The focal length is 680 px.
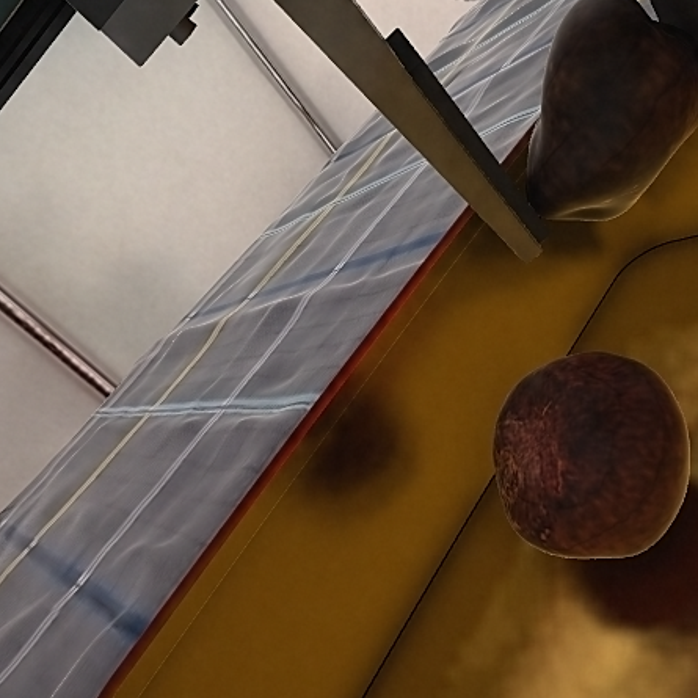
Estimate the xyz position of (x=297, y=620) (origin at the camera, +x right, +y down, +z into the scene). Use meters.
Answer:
(-0.010, 0.053, 0.126)

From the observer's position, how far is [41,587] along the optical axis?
328 mm

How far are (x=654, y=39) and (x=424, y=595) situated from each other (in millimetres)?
113

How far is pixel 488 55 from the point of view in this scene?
556mm

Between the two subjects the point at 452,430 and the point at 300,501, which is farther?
the point at 452,430

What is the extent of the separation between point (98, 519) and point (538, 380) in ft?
0.918

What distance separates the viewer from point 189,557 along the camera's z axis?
240mm

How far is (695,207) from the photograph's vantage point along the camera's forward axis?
0.174 m

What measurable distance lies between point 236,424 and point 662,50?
0.756 feet

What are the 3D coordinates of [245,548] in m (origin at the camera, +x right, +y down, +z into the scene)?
(-0.019, 0.037, 0.122)

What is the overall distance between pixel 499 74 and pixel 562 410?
1.353ft

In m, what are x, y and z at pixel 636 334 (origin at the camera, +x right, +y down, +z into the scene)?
(0.071, -0.003, 0.164)

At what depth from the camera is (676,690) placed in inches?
3.59

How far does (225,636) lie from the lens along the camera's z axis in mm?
118

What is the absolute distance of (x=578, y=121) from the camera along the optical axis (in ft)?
0.381

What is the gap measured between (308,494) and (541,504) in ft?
0.150

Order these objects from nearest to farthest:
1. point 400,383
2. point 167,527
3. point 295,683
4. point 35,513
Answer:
point 295,683, point 400,383, point 167,527, point 35,513

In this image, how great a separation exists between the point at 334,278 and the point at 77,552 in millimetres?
191

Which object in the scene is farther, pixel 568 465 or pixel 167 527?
pixel 167 527

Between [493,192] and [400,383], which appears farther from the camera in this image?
[400,383]

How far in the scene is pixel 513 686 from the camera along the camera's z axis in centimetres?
11.0

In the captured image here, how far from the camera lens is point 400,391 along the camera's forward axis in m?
0.146

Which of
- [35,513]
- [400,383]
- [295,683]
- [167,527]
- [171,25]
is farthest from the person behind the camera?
[35,513]
